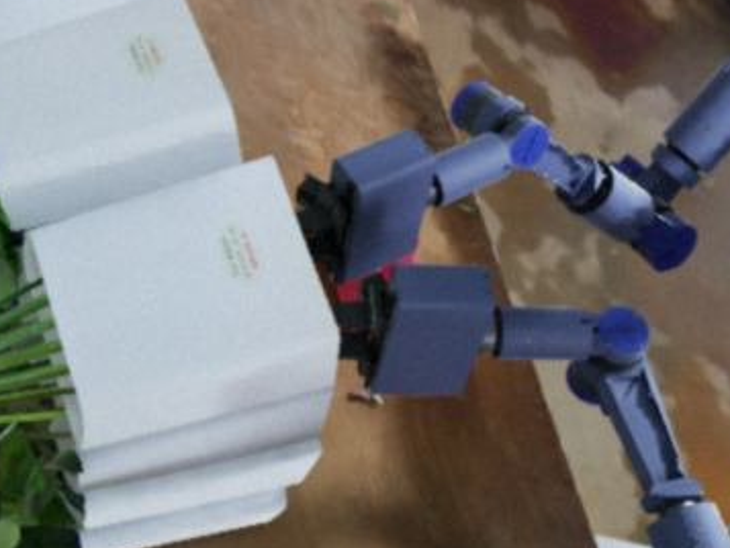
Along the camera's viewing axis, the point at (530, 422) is 6 ft out.
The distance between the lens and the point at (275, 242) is 4 ft.
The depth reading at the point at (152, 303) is 4 ft.
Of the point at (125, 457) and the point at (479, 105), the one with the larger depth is the point at (479, 105).
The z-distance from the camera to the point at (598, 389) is 5 ft.
